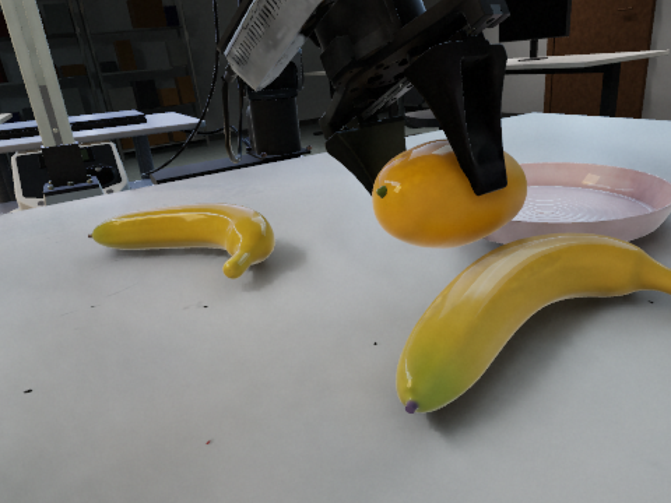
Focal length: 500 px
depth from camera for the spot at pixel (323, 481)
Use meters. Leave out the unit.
0.176

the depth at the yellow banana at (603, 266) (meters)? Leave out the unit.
0.257

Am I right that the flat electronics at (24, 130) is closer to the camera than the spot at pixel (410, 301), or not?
no

